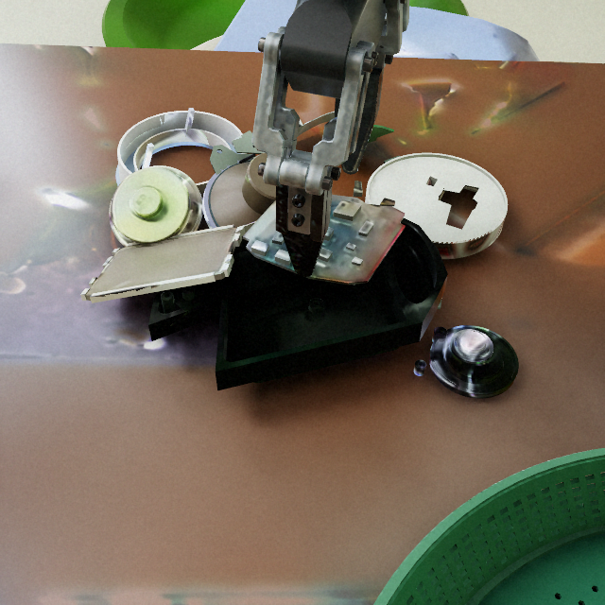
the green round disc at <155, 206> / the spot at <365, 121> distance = 12 cm
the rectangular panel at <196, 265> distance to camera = 39 cm
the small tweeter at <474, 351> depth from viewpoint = 39 cm
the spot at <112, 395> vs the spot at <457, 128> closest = The spot at <112, 395>
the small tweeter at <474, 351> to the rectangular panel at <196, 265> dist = 14 cm
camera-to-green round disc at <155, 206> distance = 44 cm
